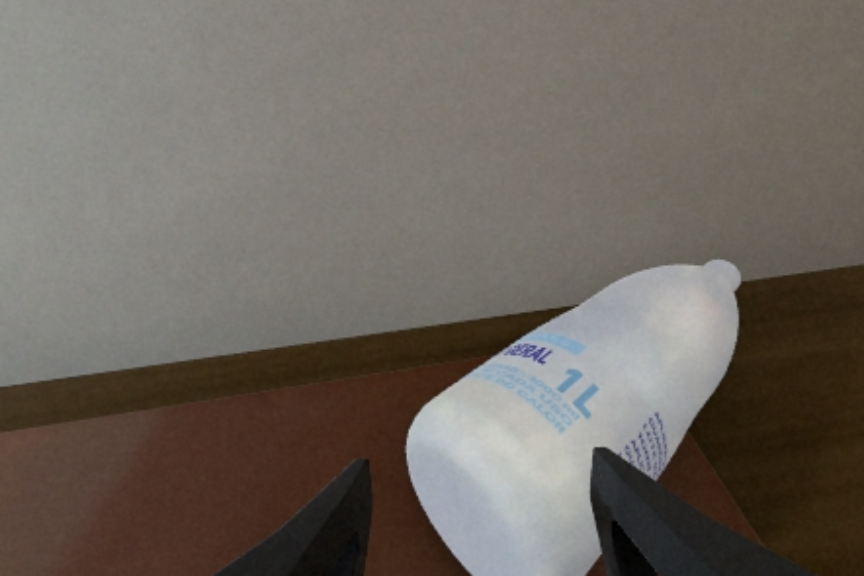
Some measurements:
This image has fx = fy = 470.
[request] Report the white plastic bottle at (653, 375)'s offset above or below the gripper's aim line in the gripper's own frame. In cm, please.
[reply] Shift 2.3 cm down.
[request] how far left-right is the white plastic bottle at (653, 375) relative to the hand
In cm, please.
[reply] Looks like 7.5 cm to the right.
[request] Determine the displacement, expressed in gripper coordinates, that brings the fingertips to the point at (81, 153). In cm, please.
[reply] Move the gripper 25.1 cm to the left, 5.5 cm up and 22.4 cm forward.
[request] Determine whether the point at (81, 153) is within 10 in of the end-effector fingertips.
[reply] No.
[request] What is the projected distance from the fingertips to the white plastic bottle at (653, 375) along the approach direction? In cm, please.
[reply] 8.2 cm in the pointing direction.
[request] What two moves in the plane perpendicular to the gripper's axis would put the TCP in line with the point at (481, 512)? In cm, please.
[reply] To center the point at (481, 512) on the tool axis, the gripper moves 0.3 cm to the right and 5.5 cm down.
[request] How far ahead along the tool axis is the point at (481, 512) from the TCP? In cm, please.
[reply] 4.3 cm more.
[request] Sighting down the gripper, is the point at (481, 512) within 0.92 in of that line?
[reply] No.
